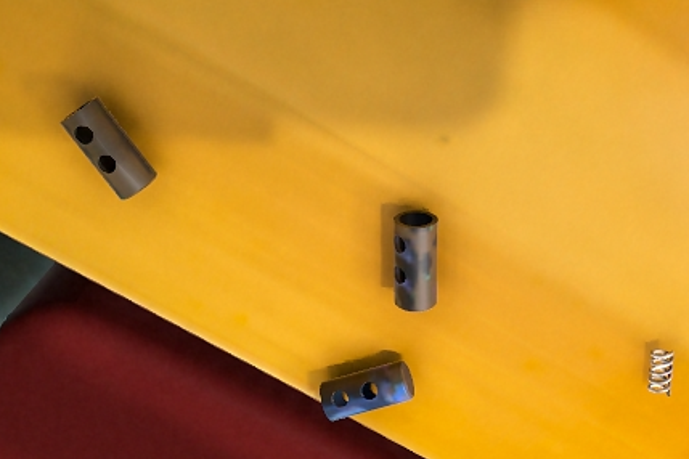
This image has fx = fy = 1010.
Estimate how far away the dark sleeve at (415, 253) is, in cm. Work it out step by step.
Physical size ≈ 2.0 cm
Edge pixels: (415, 210), (415, 312)
Size in the image = 312 − 210 = 102 px
Depth = focal length × physical size / size in the image = 1010 × 2.0 / 102 = 19.8 cm
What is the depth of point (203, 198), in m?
0.20
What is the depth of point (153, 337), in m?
0.46
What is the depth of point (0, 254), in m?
0.67
